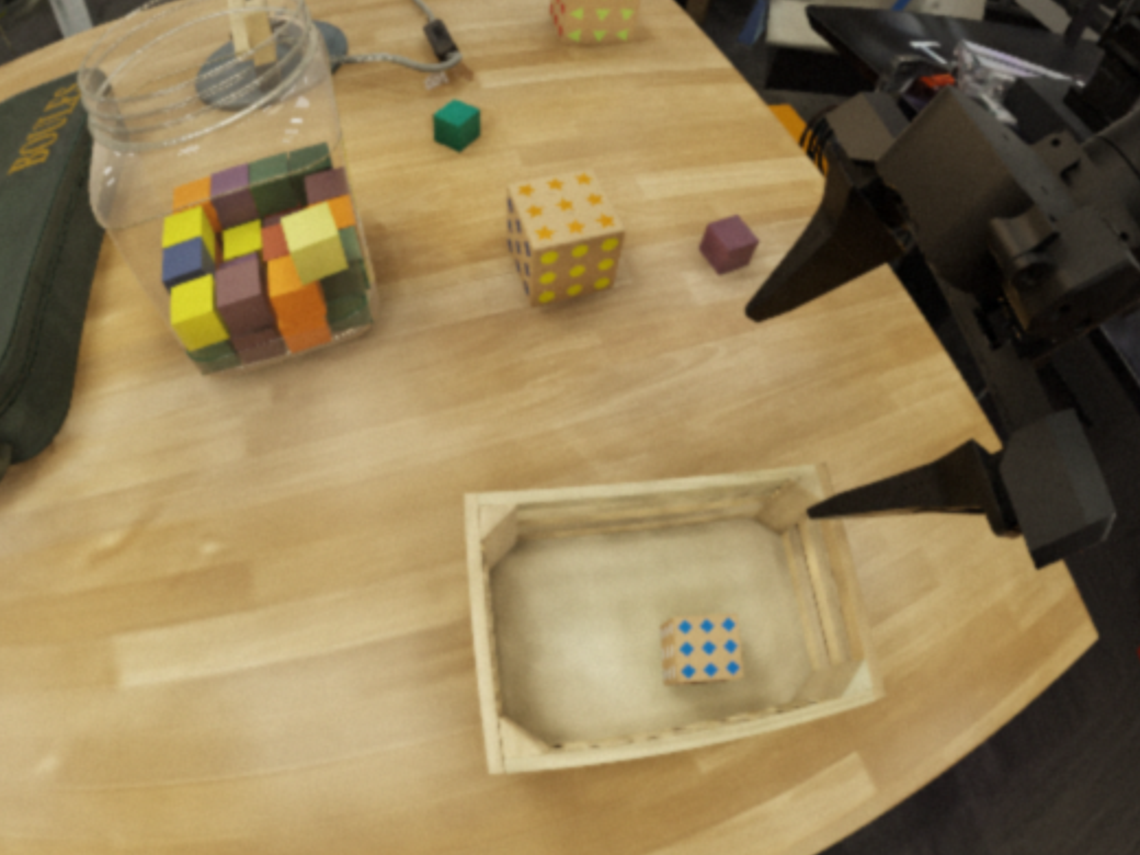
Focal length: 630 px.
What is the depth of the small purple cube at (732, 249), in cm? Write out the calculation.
Actual size ~ 3.7 cm
Endpoints: (711, 221), (745, 266)
Size in the image = sqrt((745 - 711)**2 + (266 - 221)**2) = 56 px
Distance from the camera = focal length * actual size / size in the image = 630 * 3.7 / 56 = 41.6 cm
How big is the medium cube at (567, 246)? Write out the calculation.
Actual size ~ 7.3 cm
Endpoints: (550, 175), (580, 295)
Size in the image = sqrt((580 - 550)**2 + (295 - 175)**2) = 124 px
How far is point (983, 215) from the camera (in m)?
0.13
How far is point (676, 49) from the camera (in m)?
0.56
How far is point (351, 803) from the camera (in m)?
0.20
